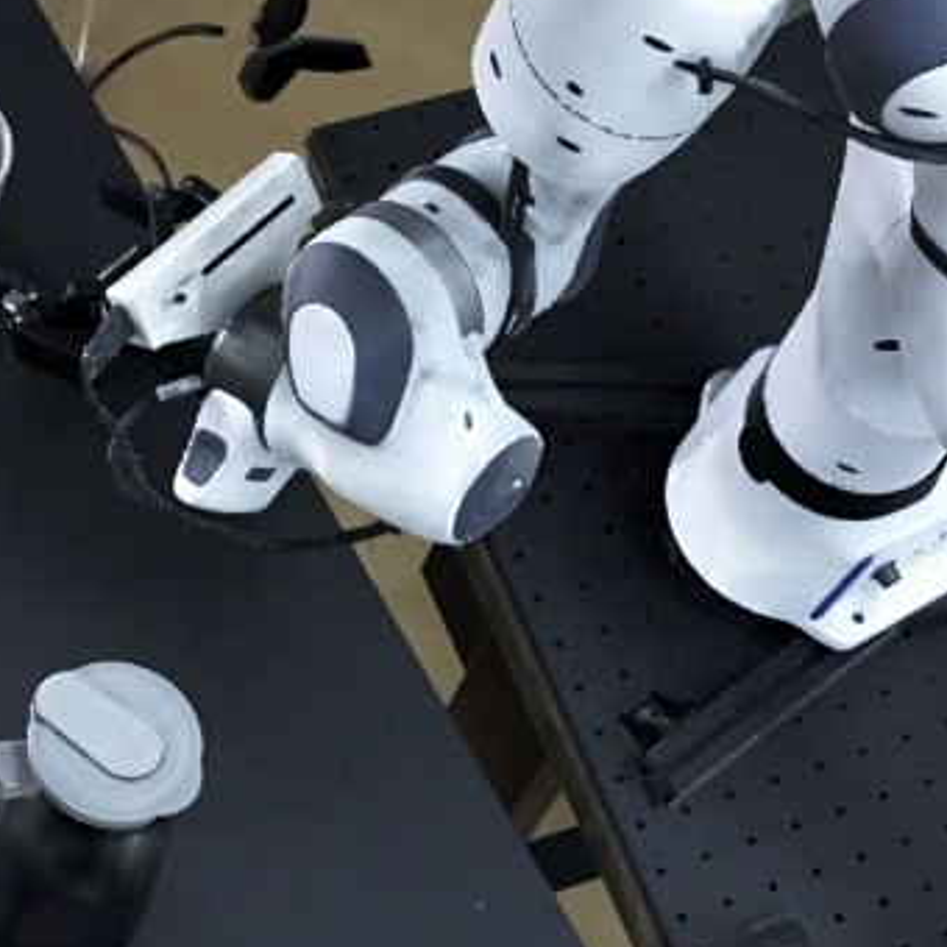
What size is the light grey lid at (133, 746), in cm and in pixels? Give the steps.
Actual size ≈ 8.7 cm
Edge pixels: (27, 746), (199, 746)
Size in the image = 199 - 27 = 172 px
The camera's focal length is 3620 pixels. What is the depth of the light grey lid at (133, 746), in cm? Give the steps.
Distance from the camera = focal length × actual size / size in the image = 3620 × 8.7 / 172 = 183.1 cm
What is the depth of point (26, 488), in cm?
212.6
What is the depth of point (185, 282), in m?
1.889
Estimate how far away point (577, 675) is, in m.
2.140
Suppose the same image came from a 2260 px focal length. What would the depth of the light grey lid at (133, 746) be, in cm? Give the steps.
Distance from the camera = focal length × actual size / size in the image = 2260 × 8.7 / 172 = 114.3 cm
